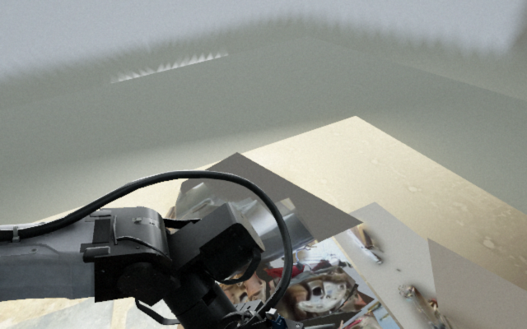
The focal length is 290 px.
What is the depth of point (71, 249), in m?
0.239
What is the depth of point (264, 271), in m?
0.573
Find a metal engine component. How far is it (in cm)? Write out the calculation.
Position in the image: (314, 294)
Edges: (309, 317), (325, 268)
Span in pixels = √((325 − 309)² + (317 − 268)²) = 52 px
Actual span ≈ 8.8 cm
Depth = focal length × actual span ÷ span in pixels = 290 × 8.8 ÷ 52 = 49.1 cm
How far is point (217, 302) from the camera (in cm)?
32.3
